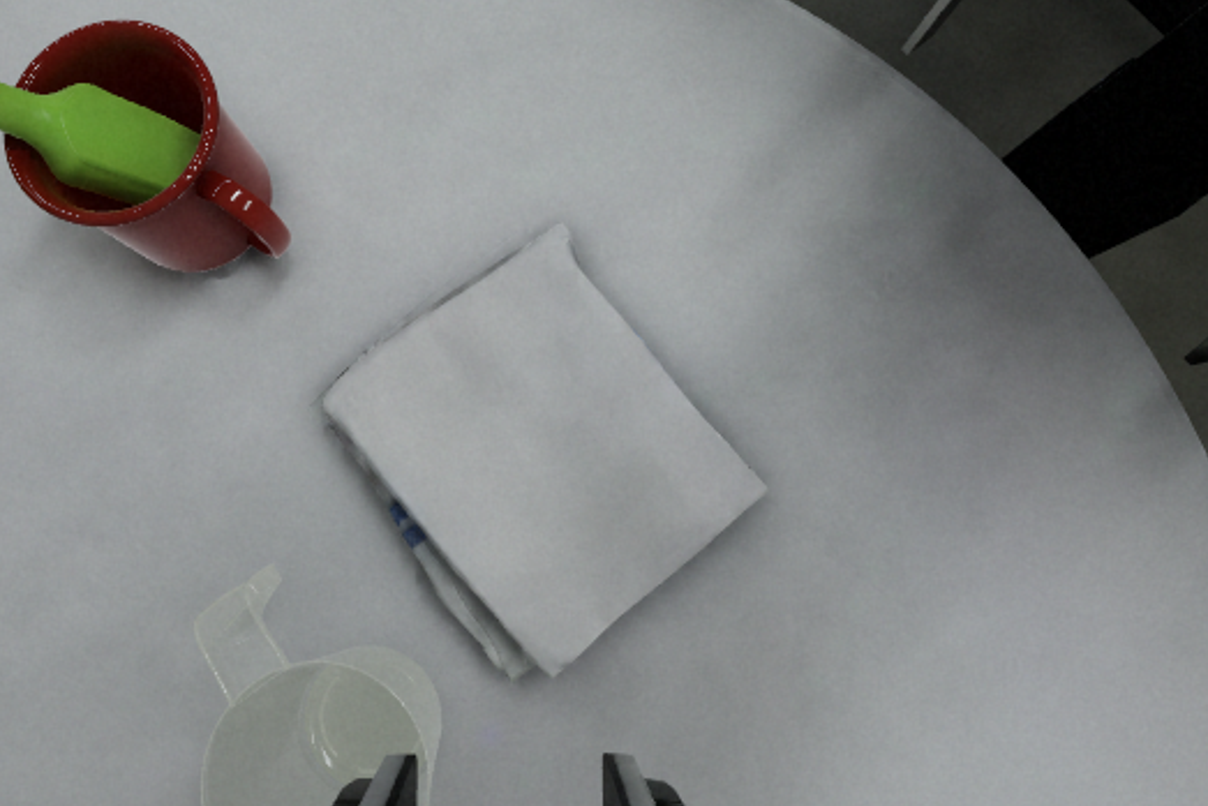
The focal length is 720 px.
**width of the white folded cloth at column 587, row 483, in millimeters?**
145 millimeters

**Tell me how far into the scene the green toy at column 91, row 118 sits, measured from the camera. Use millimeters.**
300 millimeters

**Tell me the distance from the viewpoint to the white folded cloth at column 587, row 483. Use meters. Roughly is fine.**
0.33 meters

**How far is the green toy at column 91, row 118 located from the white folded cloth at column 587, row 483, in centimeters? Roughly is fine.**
26 centimeters

